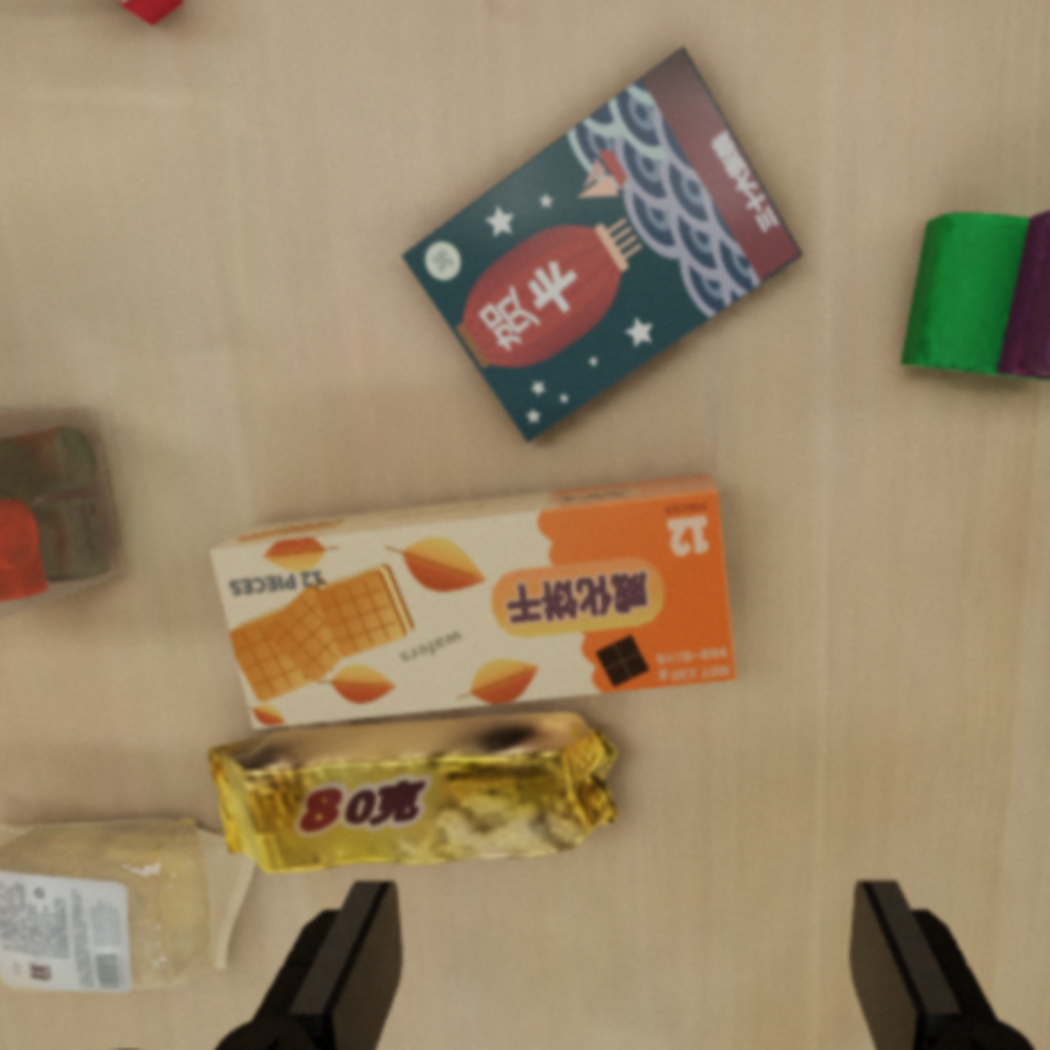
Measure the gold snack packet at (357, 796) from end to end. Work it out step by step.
Real size: about 19.6 cm
Edges: (219, 806), (603, 780)
Size in the image = sqrt((603 - 219)^2 + (806 - 780)^2) = 385 px
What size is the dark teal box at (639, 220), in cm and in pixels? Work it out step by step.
Real size: about 14.6 cm
Edges: (460, 343), (743, 150)
Size in the image = sqrt((743 - 460)^2 + (343 - 150)^2) = 343 px
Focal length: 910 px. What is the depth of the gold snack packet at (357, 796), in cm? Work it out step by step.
Depth = focal length * real size / size in the image = 910 * 19.6 / 385 = 46.3 cm
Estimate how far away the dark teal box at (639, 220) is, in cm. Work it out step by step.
Depth = focal length * real size / size in the image = 910 * 14.6 / 343 = 38.7 cm
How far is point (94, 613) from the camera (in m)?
0.46
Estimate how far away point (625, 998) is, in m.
0.52
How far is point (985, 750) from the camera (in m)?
0.47
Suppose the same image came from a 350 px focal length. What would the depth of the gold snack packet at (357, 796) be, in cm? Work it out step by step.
Depth = focal length * real size / size in the image = 350 * 19.6 / 385 = 17.8 cm
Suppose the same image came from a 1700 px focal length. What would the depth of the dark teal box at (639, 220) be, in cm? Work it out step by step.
Depth = focal length * real size / size in the image = 1700 * 14.6 / 343 = 72.4 cm
